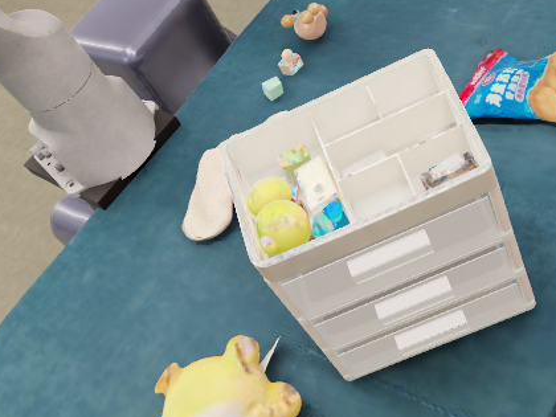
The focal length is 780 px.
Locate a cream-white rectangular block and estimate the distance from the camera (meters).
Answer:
(315,188), 0.661 meters

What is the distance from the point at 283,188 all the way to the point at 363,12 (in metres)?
0.599

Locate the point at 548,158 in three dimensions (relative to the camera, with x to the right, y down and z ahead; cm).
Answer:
(30.4, -5.7, 85.2)

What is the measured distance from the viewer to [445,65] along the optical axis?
39.86 inches

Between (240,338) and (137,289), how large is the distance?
0.263 m

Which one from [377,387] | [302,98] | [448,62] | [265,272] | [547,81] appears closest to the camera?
[265,272]

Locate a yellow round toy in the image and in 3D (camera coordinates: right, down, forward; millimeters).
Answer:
(282, 213), at (4, 4, 617)

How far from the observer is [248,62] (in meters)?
1.194

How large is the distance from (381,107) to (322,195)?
0.111 meters

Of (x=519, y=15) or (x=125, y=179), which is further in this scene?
(x=125, y=179)

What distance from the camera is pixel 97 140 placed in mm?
1085

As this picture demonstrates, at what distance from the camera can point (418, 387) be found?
75.1 cm

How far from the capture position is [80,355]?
0.967m

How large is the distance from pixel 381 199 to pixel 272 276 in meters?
0.112

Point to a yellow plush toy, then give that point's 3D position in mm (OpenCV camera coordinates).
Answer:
(236,389), at (-39, 173, 744)

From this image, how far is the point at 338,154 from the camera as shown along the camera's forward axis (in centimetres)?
66.8

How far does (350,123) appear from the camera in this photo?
710 mm

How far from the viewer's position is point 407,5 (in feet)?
3.679

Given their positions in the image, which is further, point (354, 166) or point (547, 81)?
point (547, 81)

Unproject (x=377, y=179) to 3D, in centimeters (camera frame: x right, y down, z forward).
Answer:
(8.3, -2.4, 64.3)
